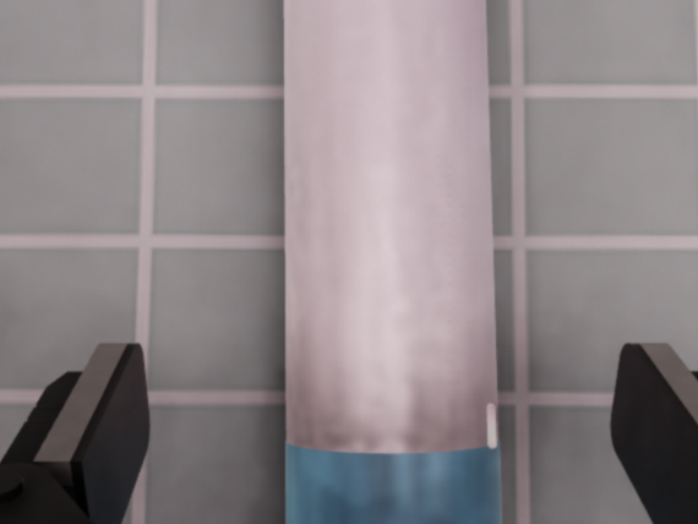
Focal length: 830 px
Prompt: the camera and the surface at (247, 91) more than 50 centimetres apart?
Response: no

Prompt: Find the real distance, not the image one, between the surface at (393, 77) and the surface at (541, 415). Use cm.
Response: about 9.3 centimetres

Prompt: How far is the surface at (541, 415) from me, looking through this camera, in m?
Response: about 0.204 metres

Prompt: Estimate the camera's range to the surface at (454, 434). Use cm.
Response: about 16.1 centimetres

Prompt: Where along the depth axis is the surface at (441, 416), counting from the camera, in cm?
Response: about 16.0 centimetres

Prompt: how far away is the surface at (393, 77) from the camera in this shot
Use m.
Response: about 0.164 metres

